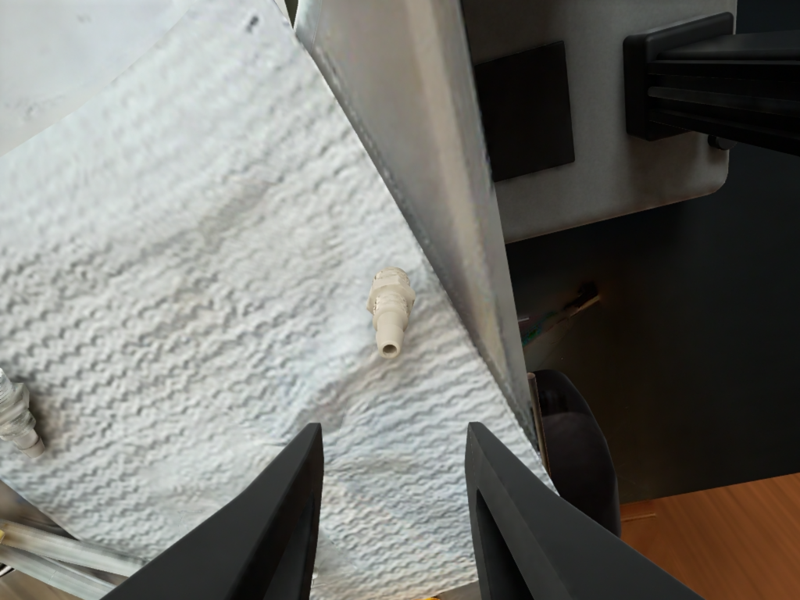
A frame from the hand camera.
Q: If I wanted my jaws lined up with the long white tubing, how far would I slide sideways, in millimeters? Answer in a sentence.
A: It's 134 millimeters left.
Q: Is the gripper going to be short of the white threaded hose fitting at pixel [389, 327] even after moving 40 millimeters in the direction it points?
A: No.
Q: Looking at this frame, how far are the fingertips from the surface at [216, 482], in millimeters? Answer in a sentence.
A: Distance is 137 millimeters.
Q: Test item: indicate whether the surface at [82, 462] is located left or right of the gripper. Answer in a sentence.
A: For the surface at [82, 462], it's left.
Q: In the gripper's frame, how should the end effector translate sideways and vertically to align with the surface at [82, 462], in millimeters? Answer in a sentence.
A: Go 135 millimeters left and 75 millimeters down.
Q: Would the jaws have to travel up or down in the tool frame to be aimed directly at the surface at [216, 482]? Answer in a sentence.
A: Move down.
